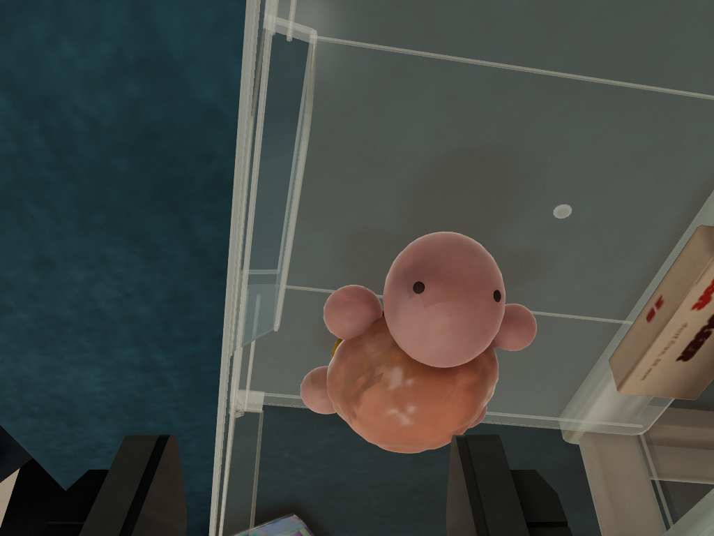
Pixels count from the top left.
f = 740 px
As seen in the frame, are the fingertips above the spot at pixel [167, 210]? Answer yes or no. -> No.
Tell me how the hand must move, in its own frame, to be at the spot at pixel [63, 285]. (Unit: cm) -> Measured from the fingertips in the tool frame, the spot at pixel [63, 285] lies 7.8 cm left, 1.6 cm down and 10.3 cm forward.
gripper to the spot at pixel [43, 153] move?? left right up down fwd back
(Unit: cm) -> Relative to the jaws and in their own frame, the spot at pixel [43, 153] is 6.9 cm left, 2.8 cm up and 8.7 cm forward.
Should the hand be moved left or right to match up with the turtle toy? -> The turtle toy lies to the gripper's right.
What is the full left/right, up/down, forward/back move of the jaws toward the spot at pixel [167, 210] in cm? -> The displacement from the fingertips to the spot at pixel [167, 210] in the end-effector frame is 4.3 cm left, 1.0 cm up and 9.3 cm forward.
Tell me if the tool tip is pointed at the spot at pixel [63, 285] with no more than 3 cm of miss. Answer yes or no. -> No
